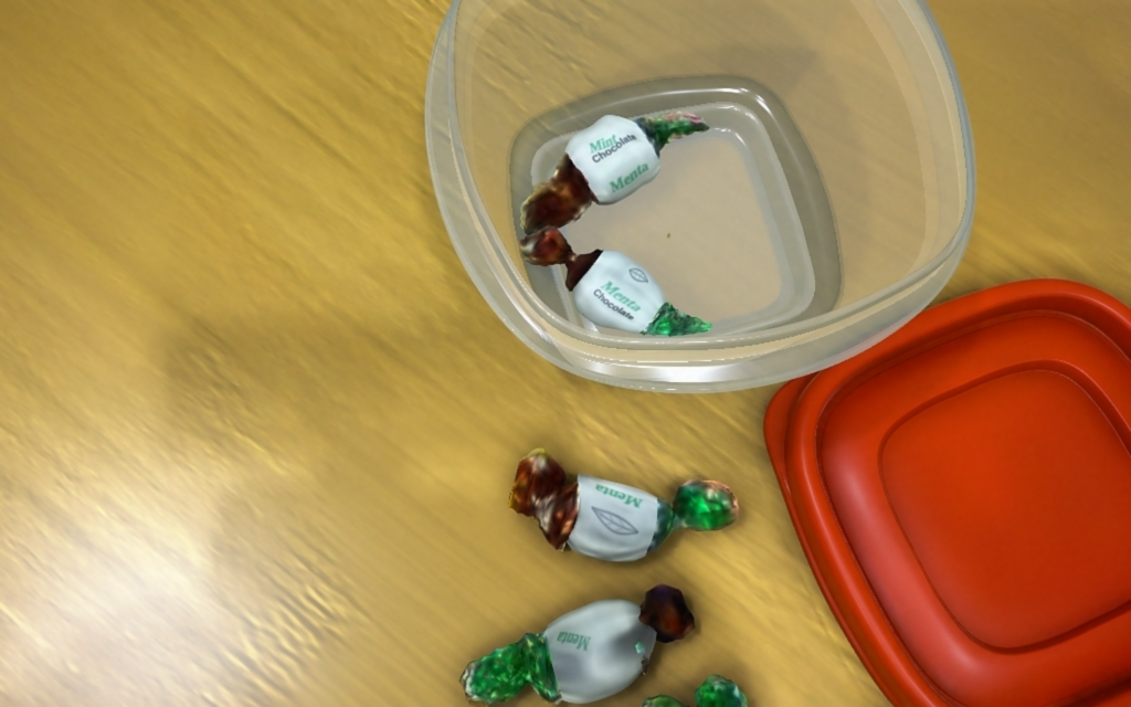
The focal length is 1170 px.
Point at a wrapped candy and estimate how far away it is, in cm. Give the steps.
Position in the image: (631, 294)
Edge pixels: (539, 229), (664, 334)
Size in the image = √((664 − 539)² + (334 − 229)²) = 163 px
Actual size ≈ 4.3 cm
Distance from the camera = focal length × actual size / size in the image = 1170 × 4.3 / 163 = 30.9 cm
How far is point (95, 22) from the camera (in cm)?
34.4
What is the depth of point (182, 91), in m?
0.34
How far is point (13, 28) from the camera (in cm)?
34.3
